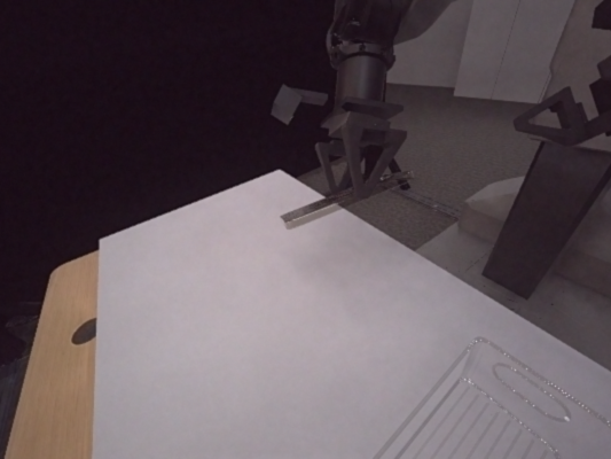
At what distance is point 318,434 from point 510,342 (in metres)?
0.25

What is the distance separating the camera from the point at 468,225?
2.989ft

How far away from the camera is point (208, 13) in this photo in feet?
3.87

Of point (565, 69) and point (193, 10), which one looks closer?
point (565, 69)

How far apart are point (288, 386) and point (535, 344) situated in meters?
0.29

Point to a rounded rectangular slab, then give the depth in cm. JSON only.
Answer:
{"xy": [328, 208], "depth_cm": 28.3}

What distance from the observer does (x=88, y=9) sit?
943mm

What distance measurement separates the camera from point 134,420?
0.936ft

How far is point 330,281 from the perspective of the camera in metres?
0.41

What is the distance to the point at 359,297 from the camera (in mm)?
378

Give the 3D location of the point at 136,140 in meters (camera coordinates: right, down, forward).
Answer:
(-0.813, -0.428, 1.200)

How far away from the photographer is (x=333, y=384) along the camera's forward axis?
291mm

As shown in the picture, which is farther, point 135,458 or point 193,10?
point 193,10

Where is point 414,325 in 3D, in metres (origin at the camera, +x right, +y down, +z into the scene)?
(0.143, 0.126, 0.335)

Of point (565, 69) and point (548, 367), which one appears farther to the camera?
point (565, 69)

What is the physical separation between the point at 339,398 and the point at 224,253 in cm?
32.7

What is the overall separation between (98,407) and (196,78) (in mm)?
1392

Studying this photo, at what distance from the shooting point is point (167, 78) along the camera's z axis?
117.7cm
